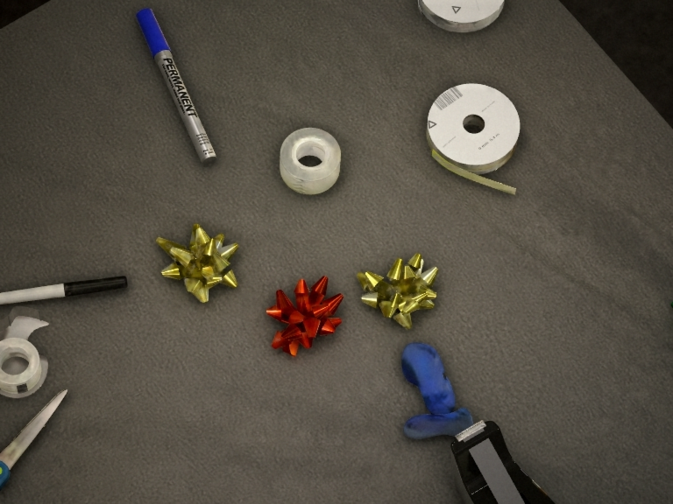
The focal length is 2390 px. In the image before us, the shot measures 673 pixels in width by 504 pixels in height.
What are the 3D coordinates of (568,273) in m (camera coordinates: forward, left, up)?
(2.083, -0.202, -0.019)

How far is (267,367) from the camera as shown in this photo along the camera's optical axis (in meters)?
2.04

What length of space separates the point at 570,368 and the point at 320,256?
0.24 metres

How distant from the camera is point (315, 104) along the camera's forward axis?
7.050 ft

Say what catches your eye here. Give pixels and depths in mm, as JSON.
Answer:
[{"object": "marker", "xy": [171, 79], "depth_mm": 2139}, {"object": "gold gift bow", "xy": [391, 303], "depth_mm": 2045}, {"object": "red gift bow", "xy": [309, 318], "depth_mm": 2033}, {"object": "clear tape roll", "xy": [325, 174], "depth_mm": 2088}, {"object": "white ribbon spool", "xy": [459, 108], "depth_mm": 2127}]

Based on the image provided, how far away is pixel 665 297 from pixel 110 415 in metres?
0.49

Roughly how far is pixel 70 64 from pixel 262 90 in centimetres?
17.5

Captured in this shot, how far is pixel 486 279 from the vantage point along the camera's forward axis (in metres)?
2.08

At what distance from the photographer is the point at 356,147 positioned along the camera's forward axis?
2130 millimetres

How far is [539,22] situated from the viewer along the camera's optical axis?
2.19m

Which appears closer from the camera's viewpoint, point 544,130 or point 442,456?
point 442,456

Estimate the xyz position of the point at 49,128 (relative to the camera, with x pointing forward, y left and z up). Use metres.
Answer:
(2.130, 0.256, 0.111)

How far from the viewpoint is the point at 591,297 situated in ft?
6.79

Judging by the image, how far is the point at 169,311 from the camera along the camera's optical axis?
6.747 ft

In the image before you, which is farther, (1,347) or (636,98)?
(636,98)

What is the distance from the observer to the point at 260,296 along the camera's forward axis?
206.5cm

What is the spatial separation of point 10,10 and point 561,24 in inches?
40.72
